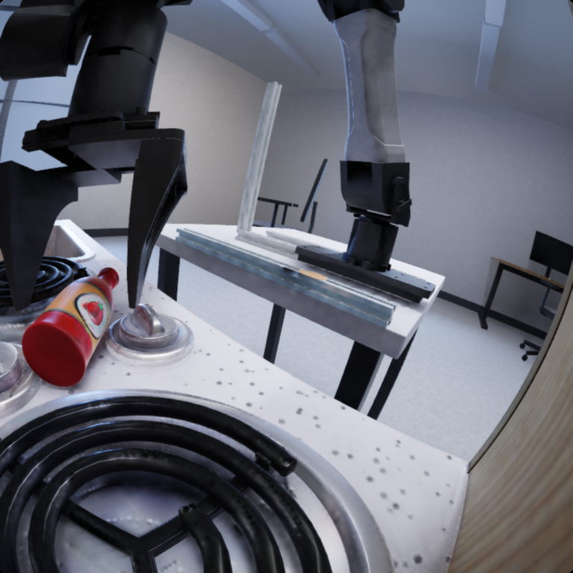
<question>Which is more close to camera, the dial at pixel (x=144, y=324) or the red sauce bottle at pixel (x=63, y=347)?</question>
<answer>red sauce bottle</answer>
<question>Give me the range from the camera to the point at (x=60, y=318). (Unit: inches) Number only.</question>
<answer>3.5</answer>
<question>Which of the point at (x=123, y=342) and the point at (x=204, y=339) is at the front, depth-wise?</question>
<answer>point at (x=123, y=342)</answer>
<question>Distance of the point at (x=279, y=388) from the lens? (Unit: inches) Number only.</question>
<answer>5.3</answer>
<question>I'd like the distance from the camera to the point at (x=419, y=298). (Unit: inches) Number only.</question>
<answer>12.0</answer>
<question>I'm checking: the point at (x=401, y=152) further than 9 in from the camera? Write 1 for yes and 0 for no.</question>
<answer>1</answer>
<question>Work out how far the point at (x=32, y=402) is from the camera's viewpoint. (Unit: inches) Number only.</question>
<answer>3.0</answer>
